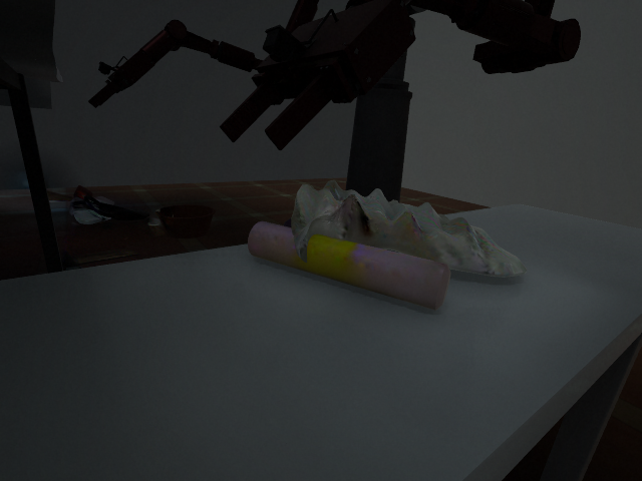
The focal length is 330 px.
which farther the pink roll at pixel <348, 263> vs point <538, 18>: point <538, 18>
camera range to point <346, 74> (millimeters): 297
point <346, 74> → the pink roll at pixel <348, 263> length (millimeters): 179
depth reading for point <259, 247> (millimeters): 262
